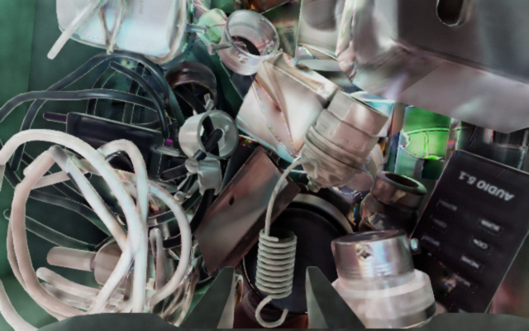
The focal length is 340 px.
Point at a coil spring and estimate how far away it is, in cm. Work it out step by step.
Location: (278, 258)
Opposite edges: (259, 236), (295, 244)
Size in pixels = sqrt((295 - 259)**2 + (244 - 236)**2) = 37 px
Physical size ~ 1.8 cm
Depth = focal length * physical size / size in pixels = 340 * 1.8 / 37 = 16.5 cm
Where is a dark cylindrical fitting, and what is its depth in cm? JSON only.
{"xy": [397, 192], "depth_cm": 16.9}
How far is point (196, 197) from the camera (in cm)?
21.3
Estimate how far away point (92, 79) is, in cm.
25.4
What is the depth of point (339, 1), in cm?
17.8
